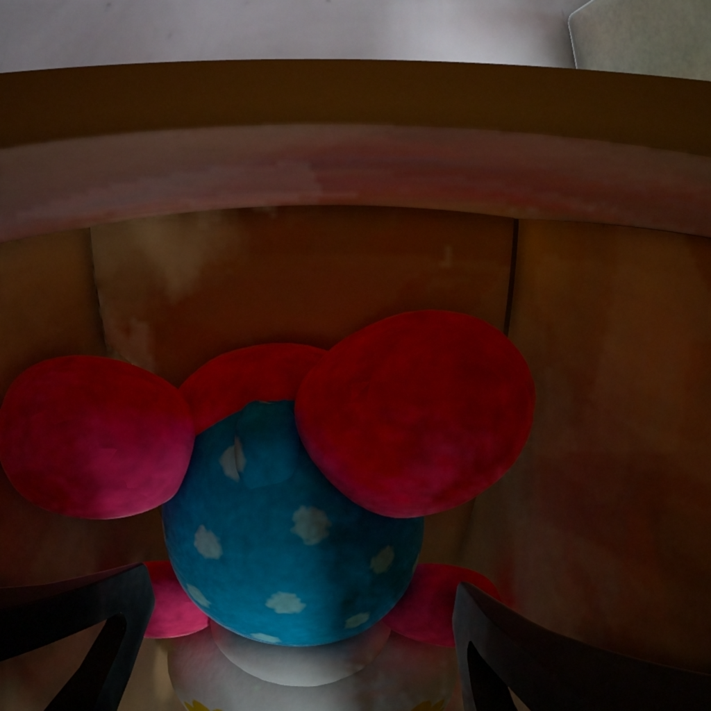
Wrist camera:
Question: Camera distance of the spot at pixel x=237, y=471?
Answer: around 6.6 cm

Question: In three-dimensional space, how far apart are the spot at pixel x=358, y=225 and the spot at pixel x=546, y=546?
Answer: around 9.3 cm

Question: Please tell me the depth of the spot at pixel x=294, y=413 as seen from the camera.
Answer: around 7.1 cm

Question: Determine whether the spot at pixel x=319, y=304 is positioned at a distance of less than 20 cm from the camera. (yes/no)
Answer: yes

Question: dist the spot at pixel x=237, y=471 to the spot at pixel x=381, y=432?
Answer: around 3.2 cm

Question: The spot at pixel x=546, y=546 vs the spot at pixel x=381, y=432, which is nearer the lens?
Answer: the spot at pixel x=381, y=432

